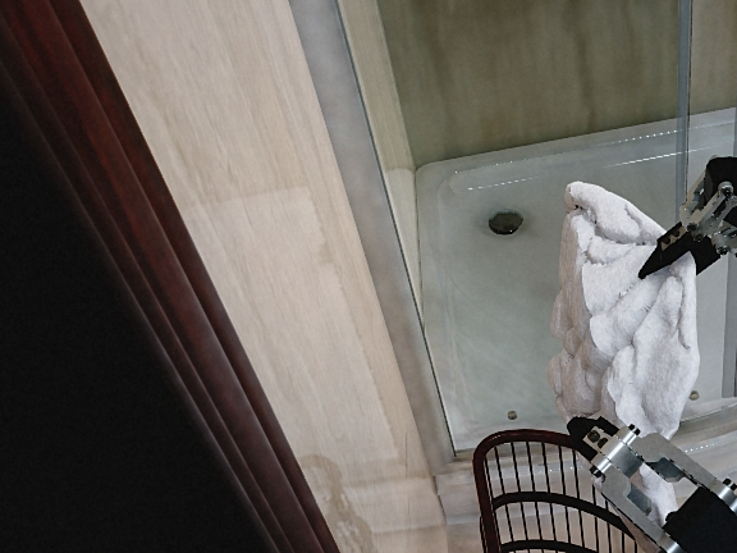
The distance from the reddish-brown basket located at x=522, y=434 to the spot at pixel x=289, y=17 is 61.9 cm.
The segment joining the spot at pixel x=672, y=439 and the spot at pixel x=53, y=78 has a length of 125.9 cm.
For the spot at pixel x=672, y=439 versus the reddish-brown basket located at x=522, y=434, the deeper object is the spot at pixel x=672, y=439.
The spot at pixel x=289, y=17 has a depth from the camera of 85.9 cm.
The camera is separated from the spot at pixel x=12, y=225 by 30.2 cm.
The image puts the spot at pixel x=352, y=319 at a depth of 93.7 cm.
